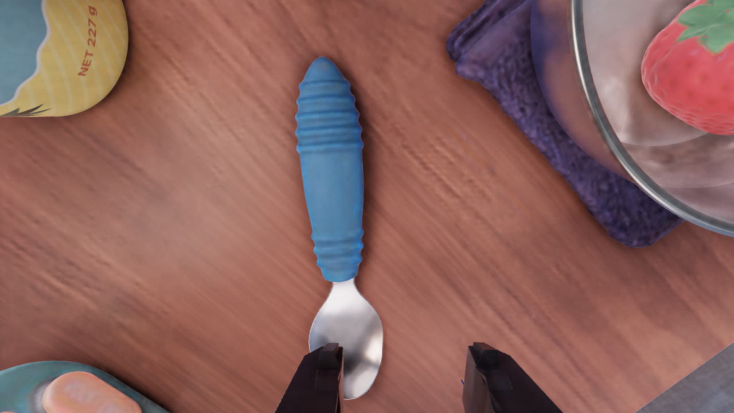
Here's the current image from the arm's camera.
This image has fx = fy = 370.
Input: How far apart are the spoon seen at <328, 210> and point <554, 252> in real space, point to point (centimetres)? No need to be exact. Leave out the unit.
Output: 10
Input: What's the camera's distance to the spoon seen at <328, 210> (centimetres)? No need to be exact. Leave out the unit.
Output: 13
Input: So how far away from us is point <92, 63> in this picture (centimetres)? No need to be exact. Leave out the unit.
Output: 12
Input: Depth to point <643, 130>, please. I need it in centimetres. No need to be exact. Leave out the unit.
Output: 13
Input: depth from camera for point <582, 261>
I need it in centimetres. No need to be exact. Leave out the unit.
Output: 15
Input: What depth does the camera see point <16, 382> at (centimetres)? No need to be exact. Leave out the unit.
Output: 14
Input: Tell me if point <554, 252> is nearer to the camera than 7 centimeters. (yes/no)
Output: No.
